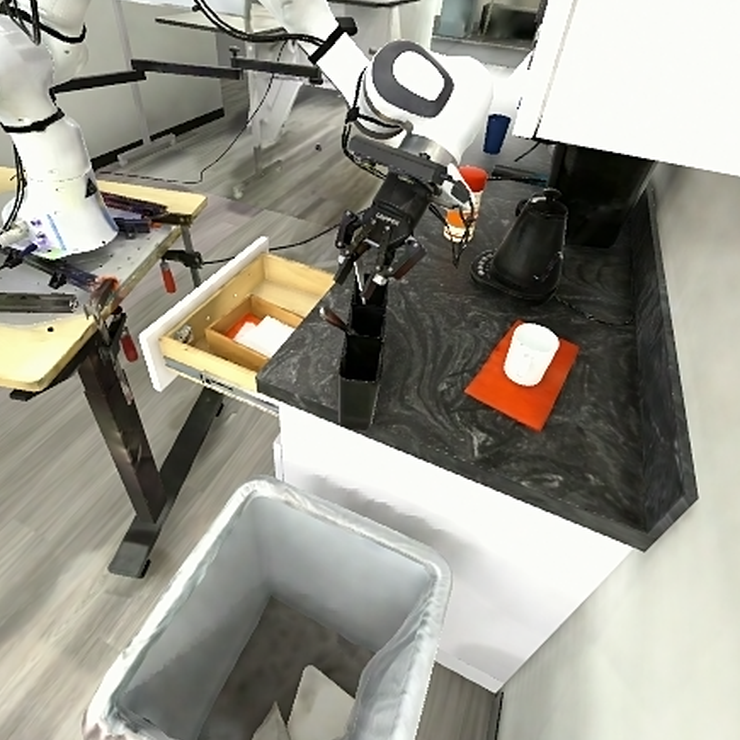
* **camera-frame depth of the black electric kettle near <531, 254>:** 91.0 cm
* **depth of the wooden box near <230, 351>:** 98.3 cm
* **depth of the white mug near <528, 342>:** 83.4 cm
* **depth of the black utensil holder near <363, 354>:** 74.0 cm
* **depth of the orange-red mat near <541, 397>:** 80.6 cm
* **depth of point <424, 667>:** 68.4 cm
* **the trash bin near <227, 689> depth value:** 101.4 cm
